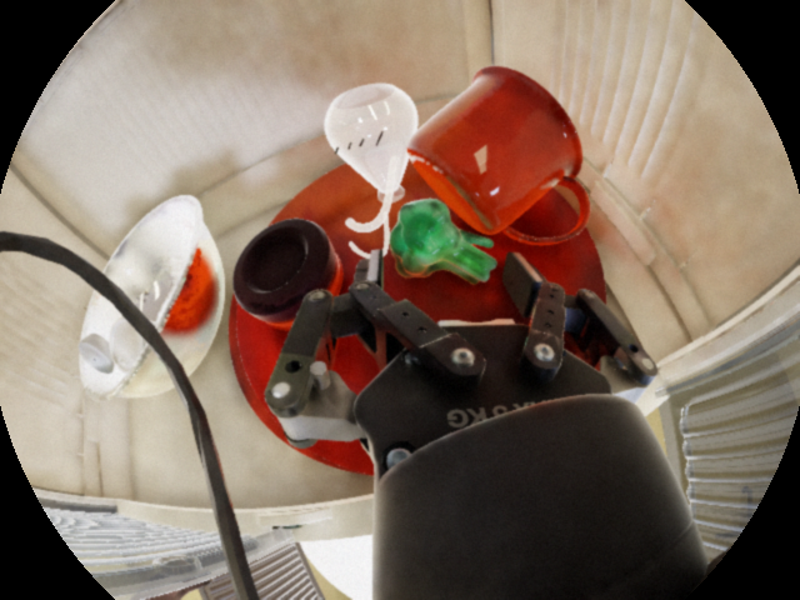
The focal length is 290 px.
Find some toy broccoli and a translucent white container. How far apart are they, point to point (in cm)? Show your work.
Toy broccoli: pixel (441, 241), depth ≈ 14.2 cm
Translucent white container: pixel (364, 121), depth ≈ 14.0 cm
Difference across the image ≈ 8.3 cm
Depth difference = 14.2 − 14.0 = 0.2 cm
Straight-line distance = √(difference across the image² + depth difference²) = √(8.3² + 0.2²) = 8.3 cm
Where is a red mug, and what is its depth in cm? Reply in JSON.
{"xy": [475, 153], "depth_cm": 11.7}
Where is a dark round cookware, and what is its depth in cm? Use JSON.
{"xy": [309, 254], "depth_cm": 14.6}
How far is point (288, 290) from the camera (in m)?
0.139
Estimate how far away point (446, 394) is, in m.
0.074
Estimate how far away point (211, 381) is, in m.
0.182
